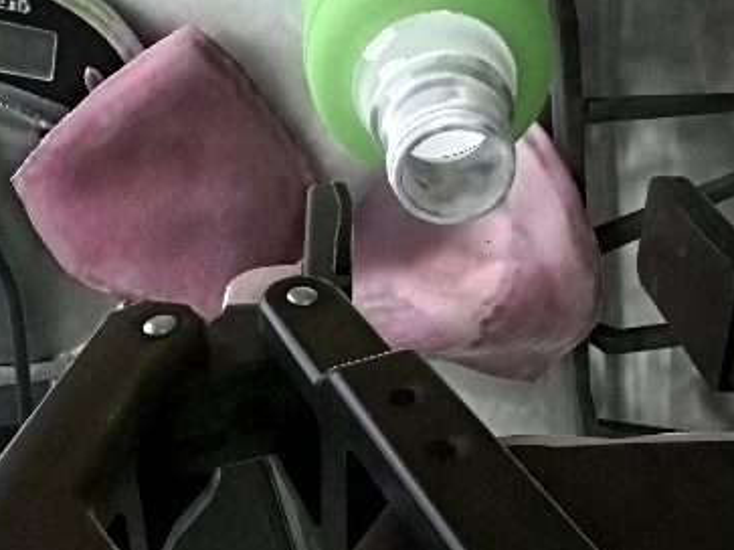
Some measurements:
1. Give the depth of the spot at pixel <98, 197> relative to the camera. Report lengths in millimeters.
Roughly 357 millimeters.
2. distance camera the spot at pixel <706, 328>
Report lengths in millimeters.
Its depth is about 143 millimeters.
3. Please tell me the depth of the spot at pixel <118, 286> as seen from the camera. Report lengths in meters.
The camera is 0.366 meters from the spot at pixel <118, 286>.
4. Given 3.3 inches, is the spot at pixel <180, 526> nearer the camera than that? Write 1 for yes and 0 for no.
0
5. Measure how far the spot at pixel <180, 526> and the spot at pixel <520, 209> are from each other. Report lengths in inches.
approx 11.1 inches
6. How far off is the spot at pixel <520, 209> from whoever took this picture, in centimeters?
Approximately 37.9 centimeters.
